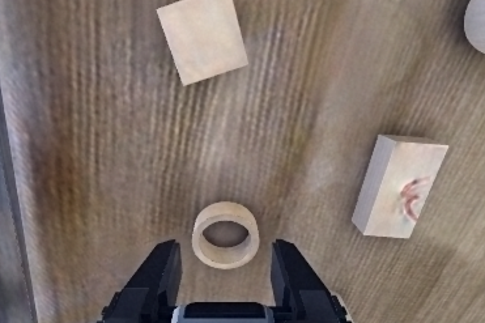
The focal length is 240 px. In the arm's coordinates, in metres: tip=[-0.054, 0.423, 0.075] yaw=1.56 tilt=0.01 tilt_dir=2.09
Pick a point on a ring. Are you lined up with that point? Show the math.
Ring: at (212, 255)
Going straight down, the gripper lands at: (226, 226)
Error right in the image ≈ -0.009 m
Error up in the image ≈ -0.015 m
Image right, in the arm's axes = (cos(yaw), sin(yaw)) = (cos(1.56), sin(1.56)) = (0.011, 1.000)
Image up, in the arm's axes = (-sin(yaw), cos(yaw)) = (-1.000, 0.011)
Move = error right · image right + error up · image up = -0.009 · (0.011, 1.000) + (-0.015) · (-1.000, 0.011) = (0.015, -0.009) m
Goal = tip + move = (-0.054, 0.423) + (0.015, -0.009) = (-0.039, 0.414) m
Distance to move = √(0.015² + (-0.009)²) = 0.017 m
Lined up (within 0.02 m)? 0.017 < 0.02, so yes
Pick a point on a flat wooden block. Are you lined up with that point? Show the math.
Flat wooden block: at (399, 204)
Going straight down, the gripper lands at: (226, 226)
Error right in the image ≈ 0.100 m
Error up in the image ≈ 0.026 m
Image right, in the arm's axes = (cos(yaw), sin(yaw)) = (cos(1.56), sin(1.56)) = (0.011, 1.000)
Image up, in the arm's axes = (-sin(yaw), cos(yaw)) = (-1.000, 0.011)
Move = error right · image right + error up · image up = 0.100 · (0.011, 1.000) + 0.026 · (-1.000, 0.011) = (-0.025, 0.100) m
Goal = tip + move = (-0.054, 0.423) + (-0.025, 0.100) = (-0.079, 0.523) m
Distance to move = √((-0.025)² + 0.100²) = 0.103 m
Lined up (within 0.02 m)? 0.103 ≥ 0.02, so no
